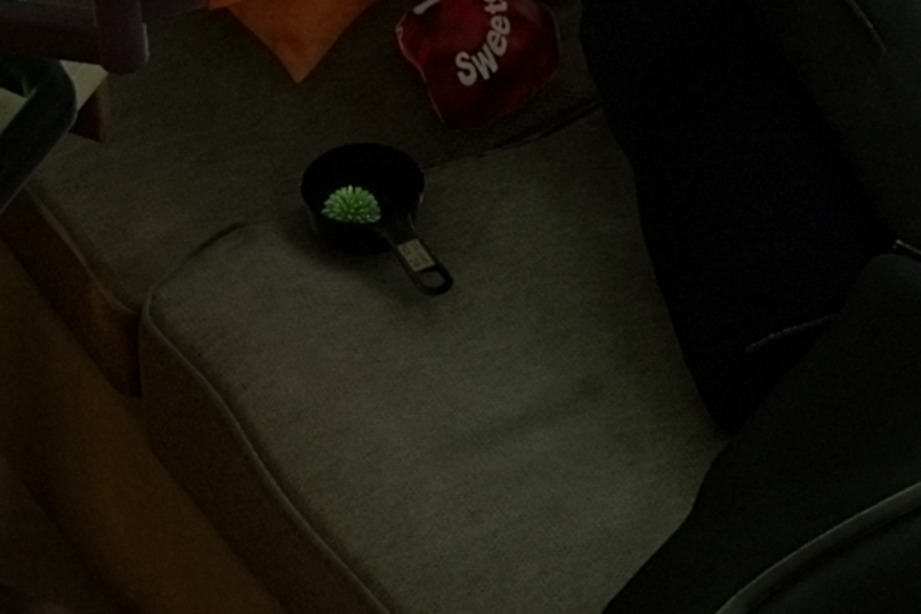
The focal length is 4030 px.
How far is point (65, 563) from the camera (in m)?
3.113
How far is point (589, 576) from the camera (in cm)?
256.4
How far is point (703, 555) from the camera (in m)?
2.430
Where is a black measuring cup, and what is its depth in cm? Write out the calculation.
Pixel: (388, 174)
Edges: (320, 240), (419, 212)
Apparent size = √((419 - 320)² + (240 - 212)²) = 103 px
True size ≈ 7.1 cm
Depth = focal length · true size / apparent size = 4030 · 7.1 / 103 = 277.8 cm
